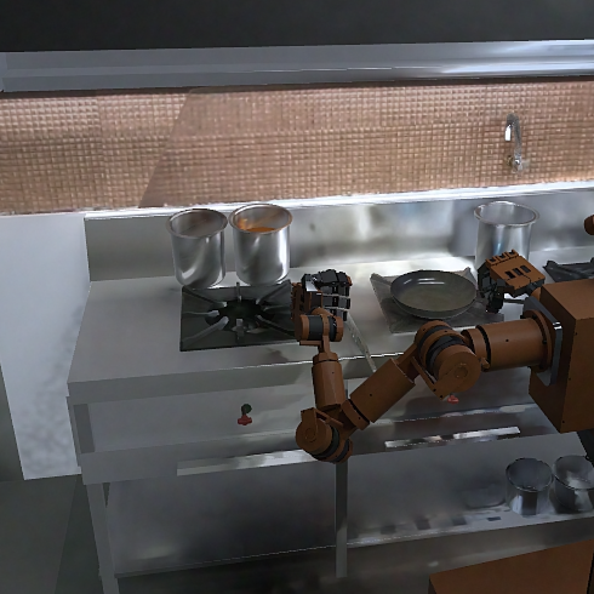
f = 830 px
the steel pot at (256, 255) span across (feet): 0.6
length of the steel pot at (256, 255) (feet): 0.9
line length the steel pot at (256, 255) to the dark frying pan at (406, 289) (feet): 1.7
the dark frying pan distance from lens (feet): 9.0
